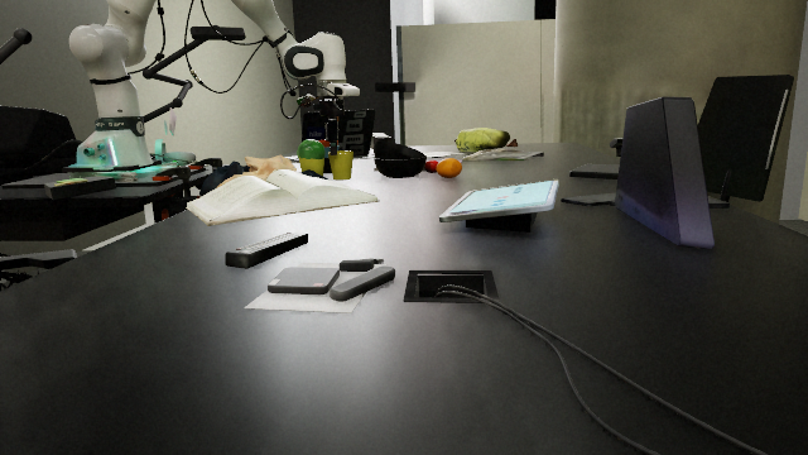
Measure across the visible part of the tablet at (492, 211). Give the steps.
True size ≈ 20.5 cm
Edge pixels: (439, 219), (554, 203)
Apparent size = sqrt((554 - 439)^2 + (219 - 203)^2) = 116 px
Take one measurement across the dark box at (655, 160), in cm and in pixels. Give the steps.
True size ≈ 25.3 cm
Edge pixels: (647, 101), (666, 238)
Apparent size = sqrt((666 - 647)^2 + (238 - 101)^2) = 138 px
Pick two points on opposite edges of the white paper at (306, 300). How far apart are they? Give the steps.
True size ≈ 13.3 cm
Edge pixels: (256, 299), (358, 302)
Apparent size = sqrt((358 - 256)^2 + (302 - 299)^2) = 102 px
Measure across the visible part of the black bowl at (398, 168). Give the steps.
True size ≈ 14.9 cm
Edge pixels: (376, 167), (425, 166)
Apparent size = sqrt((425 - 376)^2 + (167 - 166)^2) = 49 px
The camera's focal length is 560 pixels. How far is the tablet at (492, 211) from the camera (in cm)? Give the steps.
Distance = focal length * true size / apparent size = 560 * 20.5 / 116 = 99.0 cm
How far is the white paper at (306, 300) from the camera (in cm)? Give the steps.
Distance = focal length * true size / apparent size = 560 * 13.3 / 102 = 73.0 cm
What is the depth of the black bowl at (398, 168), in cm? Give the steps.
Distance = focal length * true size / apparent size = 560 * 14.9 / 49 = 170.3 cm
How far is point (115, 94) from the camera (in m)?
1.54
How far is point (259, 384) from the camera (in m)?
0.50
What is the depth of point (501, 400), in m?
0.46
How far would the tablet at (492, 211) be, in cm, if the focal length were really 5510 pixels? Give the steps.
Distance = focal length * true size / apparent size = 5510 * 20.5 / 116 = 973.8 cm
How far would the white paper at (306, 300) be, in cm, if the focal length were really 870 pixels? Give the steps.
Distance = focal length * true size / apparent size = 870 * 13.3 / 102 = 113.4 cm
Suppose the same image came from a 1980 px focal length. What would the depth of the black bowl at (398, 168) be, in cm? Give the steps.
Distance = focal length * true size / apparent size = 1980 * 14.9 / 49 = 602.1 cm
